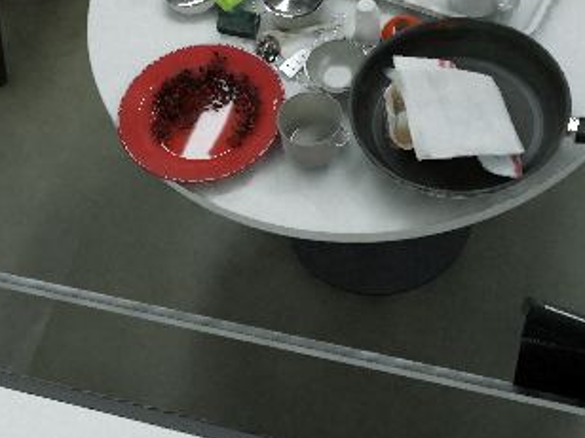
Does the camera see the white napkin near x=468, y=105 from a shorter distance than the spot at pixel x=521, y=292?
A) No B) Yes
Answer:
B
Would you say the red plate near x=187, y=150 or the spot at pixel x=179, y=237 is farther from the camera?
A) the spot at pixel x=179, y=237 B) the red plate near x=187, y=150
Answer:
A
Is the spot at pixel x=118, y=406 farther from the camera than the spot at pixel x=213, y=110?
A) No B) Yes
Answer:
B
Which is farther away in this picture, the spot at pixel x=441, y=414 or the spot at pixel x=530, y=4?
A) the spot at pixel x=441, y=414 B) the spot at pixel x=530, y=4
Answer:
A
If I'm looking through this camera, how far away is the spot at pixel x=122, y=374?
A) 232 cm B) 119 cm
Answer:
A
